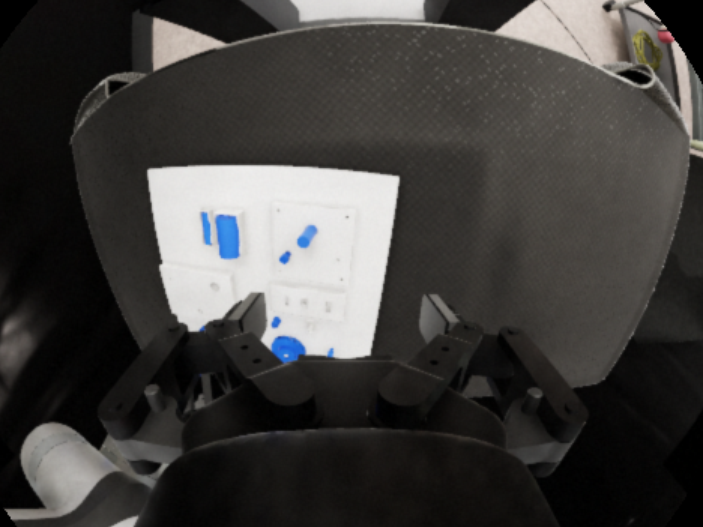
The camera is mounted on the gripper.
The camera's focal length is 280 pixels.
From the tips of the fingers, how far forward along the approach axis is the large blue cylinder @ [230, 237] in mm? Leave out the unit.
214
From the tips of the fingers, how far forward along the approach axis is point [400, 307] in mm? Leave out the unit.
242
From the tips of the fingers, how far forward along the approach axis is point [532, 123] in mm? Leave out the unit.
161
From the tips of the fingers, how far forward along the approach axis is point [329, 107] in mm? Leave out the unit.
197
Quick one: lateral offset from the jaws to the large blue cylinder @ [230, 237] in mm? Leave out the unit. Use signs: + is right.
-152
how far to strafe and how far to raise or lower to aim at point [329, 107]
Use mm. Leave out the unit. Use signs: + is right and up.
-16, 167
For alignment with point [400, 307], how should the TCP move across and up or down in its own frame in mm? Leave out the unit. Count right and up as positive.
87, -106
From the wrist camera's point of view, how high or low is the large blue cylinder @ [230, 237] relative to the gripper's aim in mm? Leave out the unit. Count up as positive.
5
